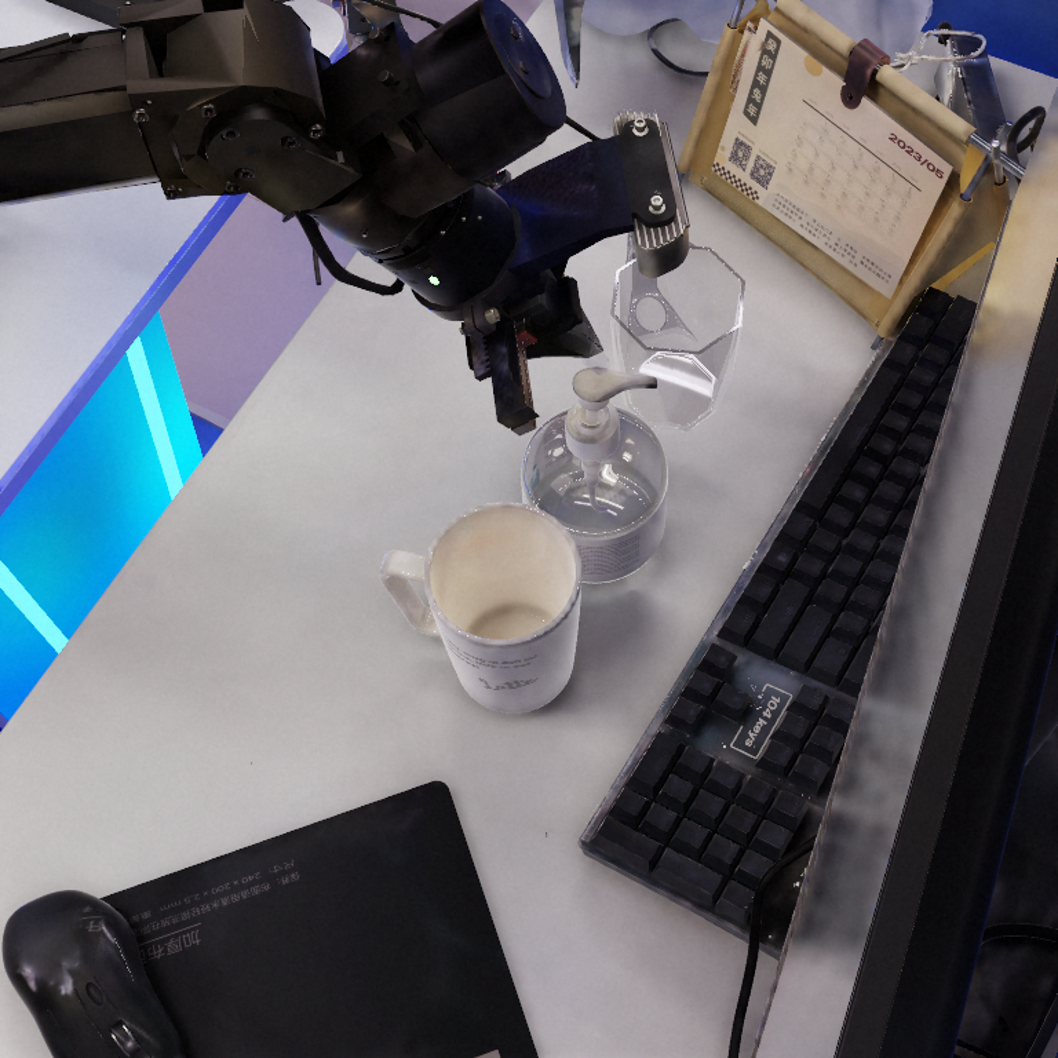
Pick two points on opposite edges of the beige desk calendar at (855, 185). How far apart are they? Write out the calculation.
Real span: about 21.2 cm
Endpoints: (701, 96), (981, 258)
Span in the image = sqrt((981 - 701)^2 + (258 - 96)^2) = 323 px
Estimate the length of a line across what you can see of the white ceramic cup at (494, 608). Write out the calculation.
Real span: about 8.9 cm
Endpoints: (443, 644), (578, 551)
Span in the image = sqrt((578 - 443)^2 + (644 - 551)^2) = 164 px
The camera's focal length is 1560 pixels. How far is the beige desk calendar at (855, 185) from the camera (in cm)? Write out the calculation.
Distance from the camera = focal length * real span / span in the image = 1560 * 21.2 / 323 = 102.4 cm
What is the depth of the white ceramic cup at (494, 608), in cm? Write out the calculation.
Distance from the camera = focal length * real span / span in the image = 1560 * 8.9 / 164 = 84.7 cm
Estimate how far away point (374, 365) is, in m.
1.030
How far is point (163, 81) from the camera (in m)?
0.569
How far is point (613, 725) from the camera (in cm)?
90.8
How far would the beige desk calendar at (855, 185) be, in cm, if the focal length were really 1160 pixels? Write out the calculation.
Distance from the camera = focal length * real span / span in the image = 1160 * 21.2 / 323 = 76.1 cm
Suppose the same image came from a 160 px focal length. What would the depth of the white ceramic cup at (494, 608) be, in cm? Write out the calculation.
Distance from the camera = focal length * real span / span in the image = 160 * 8.9 / 164 = 8.7 cm
